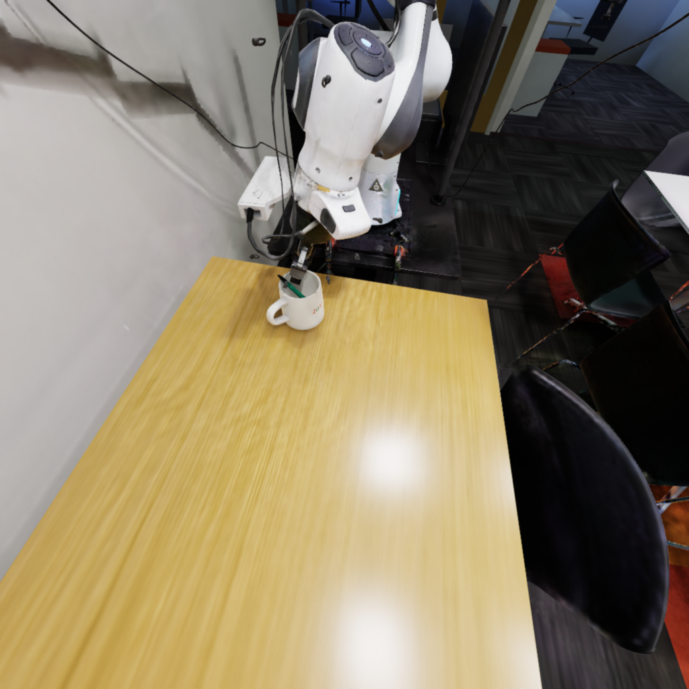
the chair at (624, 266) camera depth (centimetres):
98.5
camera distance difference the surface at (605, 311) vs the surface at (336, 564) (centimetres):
72.8
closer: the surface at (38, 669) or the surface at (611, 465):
surface at (38, 669)
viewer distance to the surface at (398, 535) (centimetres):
43.9
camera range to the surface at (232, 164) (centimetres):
105.5
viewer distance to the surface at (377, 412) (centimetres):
54.3
